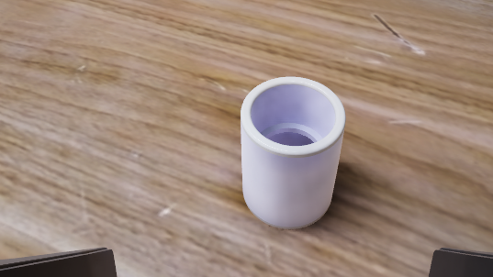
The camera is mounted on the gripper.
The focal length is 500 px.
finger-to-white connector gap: 2.8 inches
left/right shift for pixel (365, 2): Right: 2.3 inches
